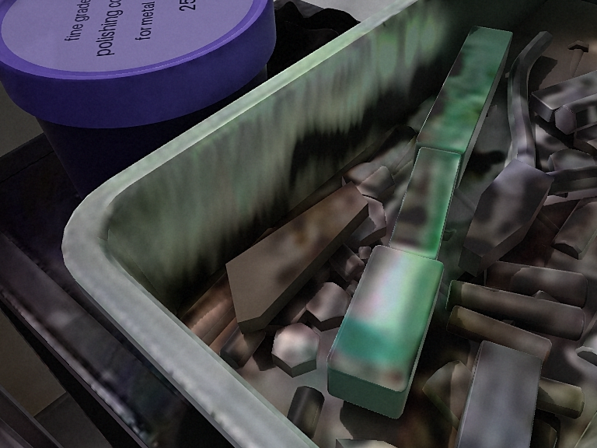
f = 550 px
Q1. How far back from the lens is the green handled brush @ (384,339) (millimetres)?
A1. 128 mm

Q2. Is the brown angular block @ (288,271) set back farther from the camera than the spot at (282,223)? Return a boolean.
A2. false

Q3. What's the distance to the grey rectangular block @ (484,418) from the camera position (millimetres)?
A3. 120 mm

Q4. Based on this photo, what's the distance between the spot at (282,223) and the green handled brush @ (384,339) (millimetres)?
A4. 67 mm

